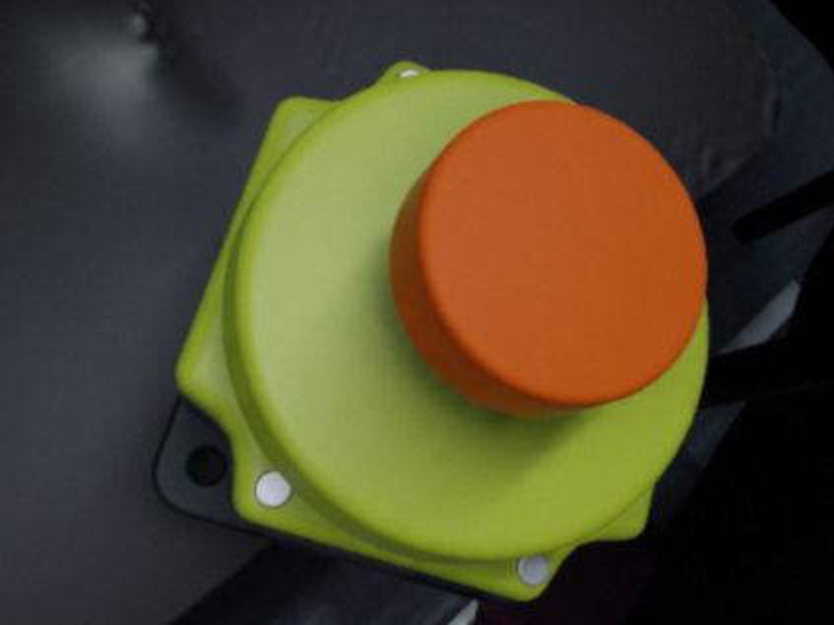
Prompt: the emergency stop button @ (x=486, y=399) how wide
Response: around 7.9 cm

